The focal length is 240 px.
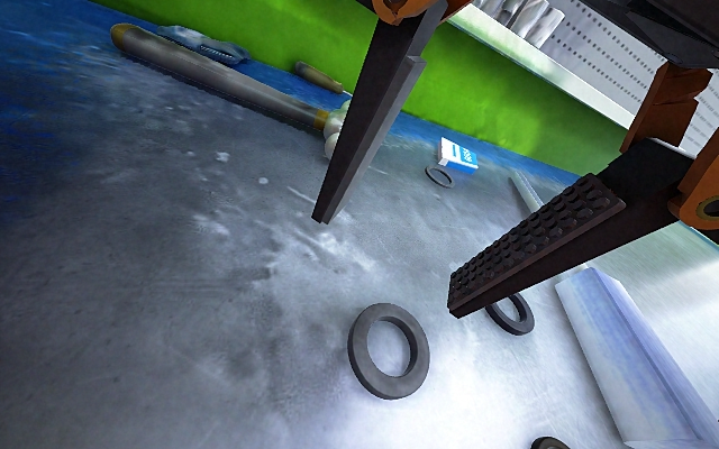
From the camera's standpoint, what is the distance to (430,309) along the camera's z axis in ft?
0.496

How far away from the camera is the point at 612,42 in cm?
37.6

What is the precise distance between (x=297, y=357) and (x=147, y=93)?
22.4cm

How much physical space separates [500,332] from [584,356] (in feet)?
0.256

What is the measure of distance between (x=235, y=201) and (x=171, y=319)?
0.074m

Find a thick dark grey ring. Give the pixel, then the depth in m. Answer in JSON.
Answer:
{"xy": [526, 319], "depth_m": 0.170}

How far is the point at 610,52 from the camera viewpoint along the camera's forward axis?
1.272 feet

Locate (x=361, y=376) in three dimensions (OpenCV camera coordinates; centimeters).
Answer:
(0.1, 6.7, 10.5)

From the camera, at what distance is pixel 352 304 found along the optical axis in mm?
132

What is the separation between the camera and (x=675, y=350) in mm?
233

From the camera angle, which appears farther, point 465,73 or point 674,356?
point 465,73

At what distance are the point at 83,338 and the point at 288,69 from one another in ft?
1.158

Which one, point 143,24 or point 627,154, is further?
point 143,24

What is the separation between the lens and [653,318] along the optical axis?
260 millimetres

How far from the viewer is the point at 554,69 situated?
0.353 meters

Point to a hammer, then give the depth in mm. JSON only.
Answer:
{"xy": [320, 119], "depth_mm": 227}

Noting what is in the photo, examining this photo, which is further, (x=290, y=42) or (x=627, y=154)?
(x=290, y=42)

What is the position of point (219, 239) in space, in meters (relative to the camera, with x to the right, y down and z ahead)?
(-0.074, 0.008, 0.128)

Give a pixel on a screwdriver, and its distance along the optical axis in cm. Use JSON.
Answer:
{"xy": [309, 72], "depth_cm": 31.9}

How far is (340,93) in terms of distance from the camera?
340 mm
